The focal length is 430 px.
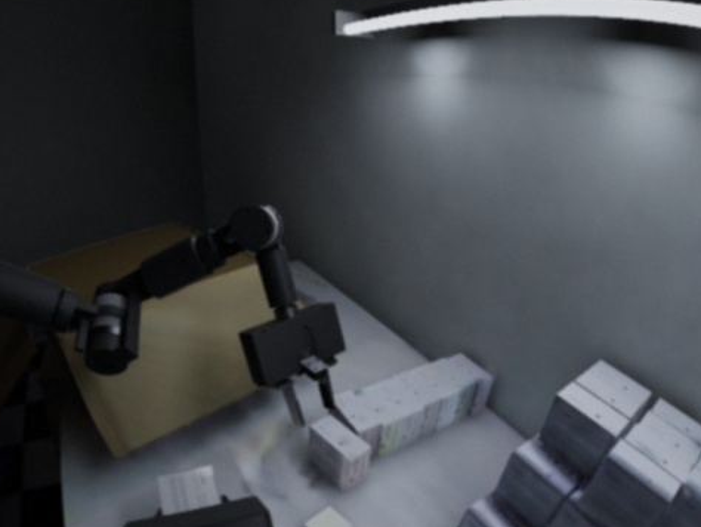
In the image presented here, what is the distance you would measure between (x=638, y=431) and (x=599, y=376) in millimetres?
112

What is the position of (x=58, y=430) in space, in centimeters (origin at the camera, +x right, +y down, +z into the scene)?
(-109.2, 61.6, 124.3)

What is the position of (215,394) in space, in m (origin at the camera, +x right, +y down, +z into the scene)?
(-0.237, 0.231, 0.700)

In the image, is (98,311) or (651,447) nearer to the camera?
(651,447)

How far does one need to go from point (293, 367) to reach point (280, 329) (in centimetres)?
6.2

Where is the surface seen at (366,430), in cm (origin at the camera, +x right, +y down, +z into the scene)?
(2.9, 26.1, 63.7)

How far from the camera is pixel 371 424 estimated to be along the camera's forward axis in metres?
0.649

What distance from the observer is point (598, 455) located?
0.434 m

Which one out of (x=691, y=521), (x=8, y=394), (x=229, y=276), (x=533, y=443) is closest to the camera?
(x=691, y=521)

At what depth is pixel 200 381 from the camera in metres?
0.702

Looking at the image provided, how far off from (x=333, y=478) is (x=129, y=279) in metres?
0.452

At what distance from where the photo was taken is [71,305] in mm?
495

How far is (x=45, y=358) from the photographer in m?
1.291

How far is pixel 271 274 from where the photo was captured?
0.615 metres

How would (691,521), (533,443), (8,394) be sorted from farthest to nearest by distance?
(8,394) → (533,443) → (691,521)

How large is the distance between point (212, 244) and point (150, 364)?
0.902ft

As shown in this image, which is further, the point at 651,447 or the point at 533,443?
the point at 533,443

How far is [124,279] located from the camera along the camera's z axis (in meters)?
0.582

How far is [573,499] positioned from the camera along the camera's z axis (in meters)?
0.417

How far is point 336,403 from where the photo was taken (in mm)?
691

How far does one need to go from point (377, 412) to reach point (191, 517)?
376 mm

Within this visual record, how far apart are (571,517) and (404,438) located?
34.1 cm

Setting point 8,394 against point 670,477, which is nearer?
point 670,477
